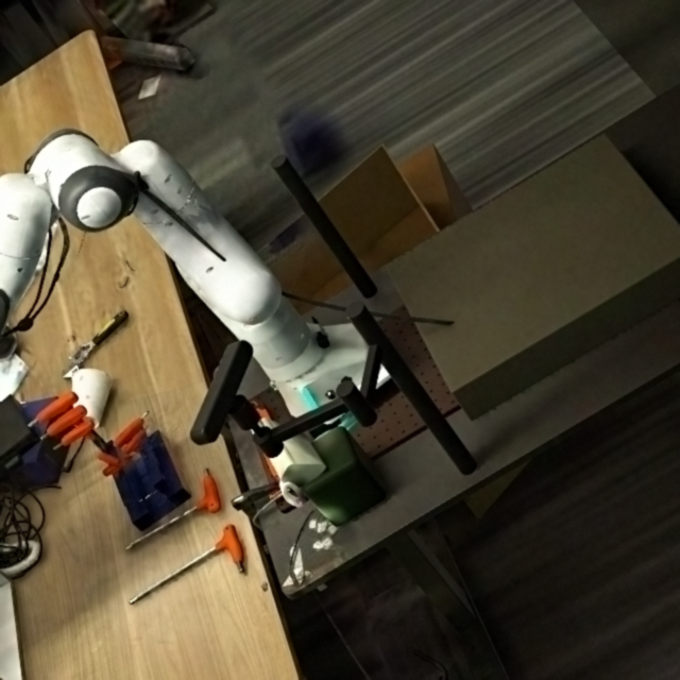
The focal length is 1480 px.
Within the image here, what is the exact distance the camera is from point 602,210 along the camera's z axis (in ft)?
8.579

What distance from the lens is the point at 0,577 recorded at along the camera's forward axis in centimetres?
295.2

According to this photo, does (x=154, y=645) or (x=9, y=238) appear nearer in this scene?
(x=9, y=238)

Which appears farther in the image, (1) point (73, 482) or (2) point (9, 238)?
(1) point (73, 482)

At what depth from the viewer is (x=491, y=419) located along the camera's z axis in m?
2.554

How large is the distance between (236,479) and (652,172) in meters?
0.984

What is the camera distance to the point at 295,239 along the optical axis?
143.42 inches

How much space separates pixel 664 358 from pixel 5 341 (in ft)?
5.380

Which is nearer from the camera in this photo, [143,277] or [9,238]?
[9,238]

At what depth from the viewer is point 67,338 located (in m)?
3.432

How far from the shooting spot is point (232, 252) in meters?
2.399

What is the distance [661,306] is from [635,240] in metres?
0.121

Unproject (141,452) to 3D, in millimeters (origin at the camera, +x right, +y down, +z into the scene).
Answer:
(-392, 222, 2920)

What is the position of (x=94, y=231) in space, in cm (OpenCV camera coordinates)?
(-37.3, -16.5, 223.9)

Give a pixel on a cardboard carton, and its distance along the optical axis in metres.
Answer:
(385,202), 3.722 metres

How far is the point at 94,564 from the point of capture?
290.8 centimetres

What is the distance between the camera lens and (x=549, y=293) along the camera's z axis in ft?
8.360

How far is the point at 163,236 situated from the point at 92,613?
85.0 cm

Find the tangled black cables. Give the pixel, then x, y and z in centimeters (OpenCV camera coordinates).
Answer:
(13,548), at (-67.1, 42.9, 303.3)

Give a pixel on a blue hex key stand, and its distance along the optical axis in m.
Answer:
(155, 486), 2.855 m
